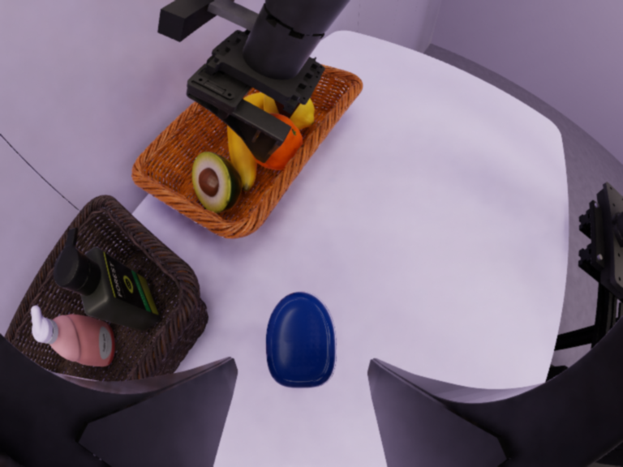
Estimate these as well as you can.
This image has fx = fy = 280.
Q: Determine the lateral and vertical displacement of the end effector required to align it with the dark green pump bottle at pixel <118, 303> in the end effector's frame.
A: Aligning the claw with the dark green pump bottle at pixel <118, 303> in the gripper's frame takes 163 mm left and 37 mm down.
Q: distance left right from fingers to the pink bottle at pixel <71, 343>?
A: 227 mm left or so.
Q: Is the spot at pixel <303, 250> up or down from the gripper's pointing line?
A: To aim directly at the spot at pixel <303, 250>, the end effector must shift, in its own frame, down.
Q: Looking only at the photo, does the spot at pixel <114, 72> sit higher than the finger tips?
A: Yes.
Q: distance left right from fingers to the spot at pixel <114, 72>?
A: 212 mm left or so.
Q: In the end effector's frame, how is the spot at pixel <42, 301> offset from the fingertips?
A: In the end effector's own frame, reaching the spot at pixel <42, 301> takes a move of 295 mm left, 51 mm down and 68 mm forward.
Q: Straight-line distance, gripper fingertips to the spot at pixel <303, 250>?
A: approx 202 mm
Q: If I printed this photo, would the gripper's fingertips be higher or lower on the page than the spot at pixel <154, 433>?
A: The gripper's fingertips are higher in the photo.
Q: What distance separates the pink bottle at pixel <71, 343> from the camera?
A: The pink bottle at pixel <71, 343> sits about 183 mm away.
